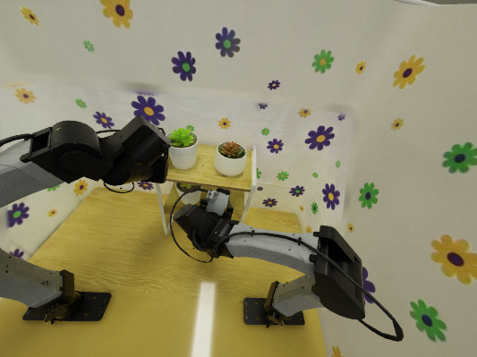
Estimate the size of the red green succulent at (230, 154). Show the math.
Actual size ≈ 10.3 cm
Edge pixels: (227, 175), (233, 142)
Apparent size = √((233 - 227)² + (175 - 142)²) = 34 px
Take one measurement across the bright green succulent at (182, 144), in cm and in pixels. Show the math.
Actual size ≈ 12.1 cm
Edge pixels: (180, 127), (187, 168)
Apparent size = √((187 - 180)² + (168 - 127)²) = 42 px
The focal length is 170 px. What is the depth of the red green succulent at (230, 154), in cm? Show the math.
Distance from the camera = focal length × actual size / apparent size = 170 × 10.3 / 34 = 51.5 cm
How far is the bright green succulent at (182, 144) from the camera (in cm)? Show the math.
Distance from the camera = focal length × actual size / apparent size = 170 × 12.1 / 42 = 49.0 cm
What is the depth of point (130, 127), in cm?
28.5
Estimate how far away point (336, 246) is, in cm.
31.4
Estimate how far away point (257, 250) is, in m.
0.337
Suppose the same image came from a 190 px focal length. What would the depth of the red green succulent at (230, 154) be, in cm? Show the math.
Distance from the camera = focal length × actual size / apparent size = 190 × 10.3 / 34 = 57.6 cm
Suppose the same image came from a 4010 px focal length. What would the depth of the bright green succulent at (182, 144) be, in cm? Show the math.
Distance from the camera = focal length × actual size / apparent size = 4010 × 12.1 / 42 = 1155.3 cm
